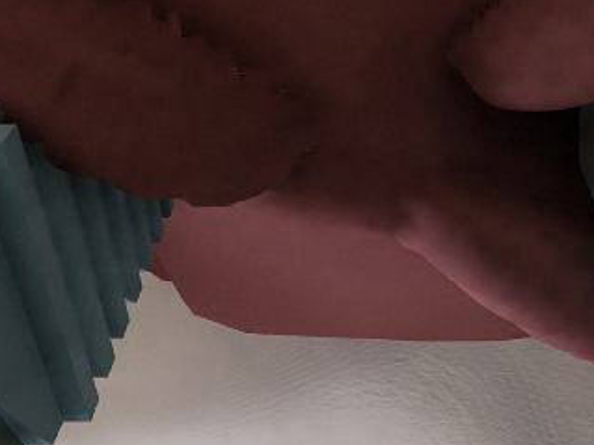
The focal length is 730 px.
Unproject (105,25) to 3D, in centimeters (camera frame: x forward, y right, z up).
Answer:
(4.7, -1.2, 1.3)

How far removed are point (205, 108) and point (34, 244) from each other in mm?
13

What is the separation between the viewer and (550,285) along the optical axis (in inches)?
2.35

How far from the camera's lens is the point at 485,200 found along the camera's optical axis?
6.5 cm

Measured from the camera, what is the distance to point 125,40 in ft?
0.16

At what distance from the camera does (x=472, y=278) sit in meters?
0.06

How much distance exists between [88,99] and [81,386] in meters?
0.02

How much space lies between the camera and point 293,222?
0.242ft

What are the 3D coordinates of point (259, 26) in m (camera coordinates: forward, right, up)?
(0.058, -0.003, 0.016)

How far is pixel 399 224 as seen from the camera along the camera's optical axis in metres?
0.07

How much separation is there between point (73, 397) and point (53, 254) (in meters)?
0.01

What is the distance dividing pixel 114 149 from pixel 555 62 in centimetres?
3.3

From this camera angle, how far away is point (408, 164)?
66 mm

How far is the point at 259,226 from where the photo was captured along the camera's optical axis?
0.266 ft

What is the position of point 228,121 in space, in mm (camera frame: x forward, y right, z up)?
(48, -4, 7)

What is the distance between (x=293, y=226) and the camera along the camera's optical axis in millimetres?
76

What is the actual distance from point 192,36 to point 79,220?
0.02 m
